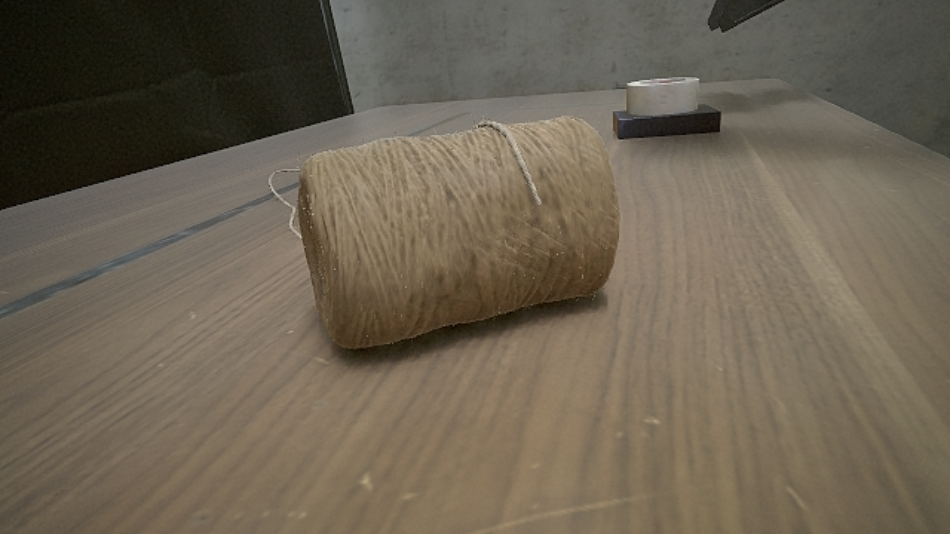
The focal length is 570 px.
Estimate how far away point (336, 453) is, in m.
0.15
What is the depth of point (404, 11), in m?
1.10
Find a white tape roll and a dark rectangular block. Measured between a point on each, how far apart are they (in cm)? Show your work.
White tape roll: at (668, 95), depth ≈ 52.8 cm
Dark rectangular block: at (624, 129), depth ≈ 54.0 cm
Gap across the image ≈ 4.7 cm
Depth gap = 54.0 − 52.8 = 1.2 cm
Total distance = √(gap across the image² + depth gap²) = √(4.7² + 1.2²) = 4.9 cm
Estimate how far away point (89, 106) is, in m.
0.59
